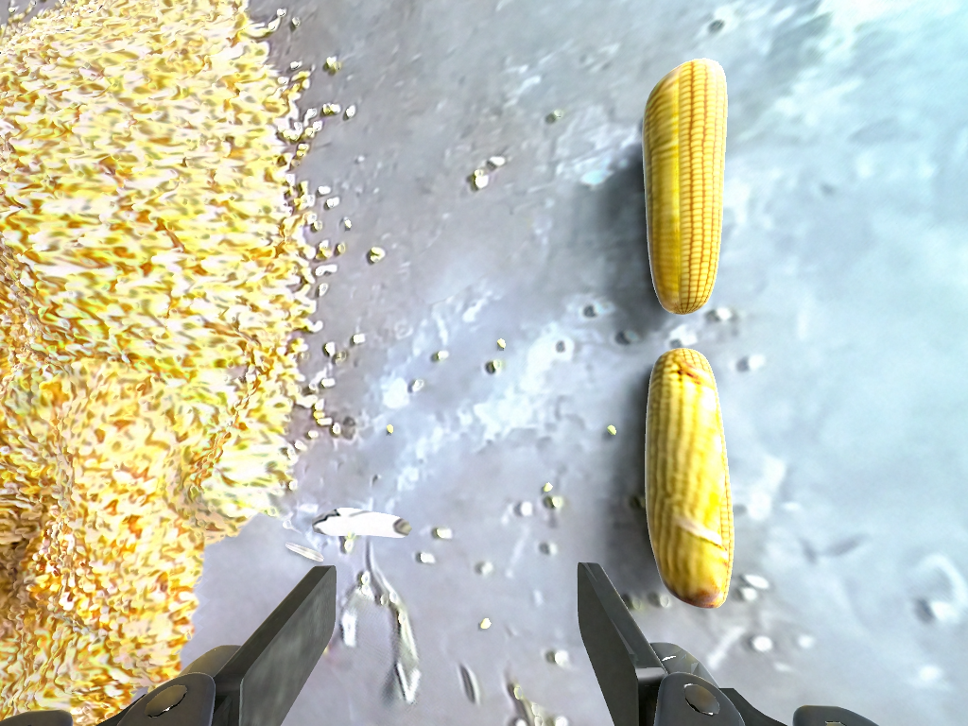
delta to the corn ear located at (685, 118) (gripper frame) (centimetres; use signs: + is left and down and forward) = [-16, -26, +11]
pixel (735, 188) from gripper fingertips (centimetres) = 37
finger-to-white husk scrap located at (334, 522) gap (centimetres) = 27
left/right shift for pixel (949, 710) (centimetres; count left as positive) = -36
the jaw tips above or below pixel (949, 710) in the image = above
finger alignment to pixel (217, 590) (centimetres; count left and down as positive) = [+29, +17]
